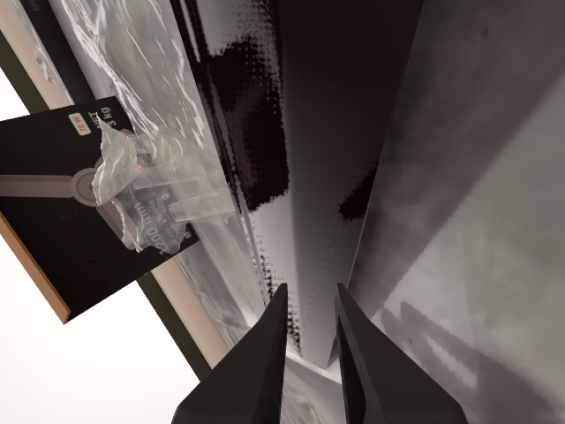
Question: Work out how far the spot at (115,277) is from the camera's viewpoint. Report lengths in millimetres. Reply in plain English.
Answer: 452mm, roughly.

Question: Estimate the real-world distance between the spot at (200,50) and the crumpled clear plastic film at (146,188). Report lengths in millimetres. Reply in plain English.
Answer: About 173mm.

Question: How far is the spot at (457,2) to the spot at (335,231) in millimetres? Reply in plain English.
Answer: I'd say 92mm.

